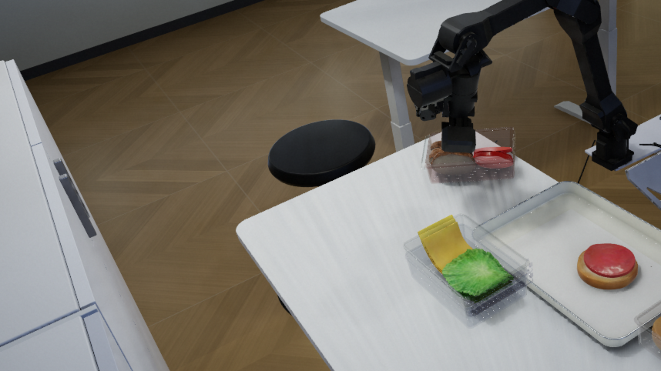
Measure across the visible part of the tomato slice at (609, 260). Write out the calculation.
True span ≈ 8.4 cm
Endpoints: (583, 260), (635, 260)
Apparent span = 635 − 583 = 52 px
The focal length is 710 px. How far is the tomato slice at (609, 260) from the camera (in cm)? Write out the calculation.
Distance = focal length × true span ÷ apparent span = 710 × 8.4 ÷ 52 = 114.7 cm
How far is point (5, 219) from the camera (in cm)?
85.4
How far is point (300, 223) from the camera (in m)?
1.484
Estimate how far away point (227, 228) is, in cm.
297.9
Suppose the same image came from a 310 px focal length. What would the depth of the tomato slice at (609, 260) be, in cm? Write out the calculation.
Distance = focal length × true span ÷ apparent span = 310 × 8.4 ÷ 52 = 50.1 cm
